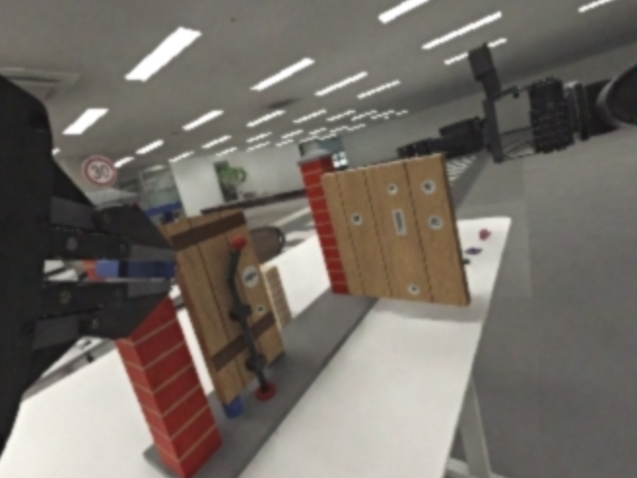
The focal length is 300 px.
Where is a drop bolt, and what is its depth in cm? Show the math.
Location: (241, 241)
Endpoints: (234, 310), (236, 237)
Size in the image = √((236 − 234)² + (310 − 237)²) = 73 px
True size ≈ 7.8 cm
Depth = focal length × true size / size in the image = 300 × 7.8 / 73 = 32.1 cm
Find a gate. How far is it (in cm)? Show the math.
Location: (201, 234)
Endpoints: (199, 215), (254, 376)
Size in the image = √((254 − 199)² + (376 − 215)²) = 170 px
True size ≈ 18.9 cm
Depth = focal length × true size / size in the image = 300 × 18.9 / 170 = 33.4 cm
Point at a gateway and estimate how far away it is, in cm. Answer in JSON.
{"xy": [202, 447], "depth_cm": 27.1}
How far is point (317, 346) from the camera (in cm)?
40.0
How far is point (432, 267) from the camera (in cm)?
37.9
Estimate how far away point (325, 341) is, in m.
0.41
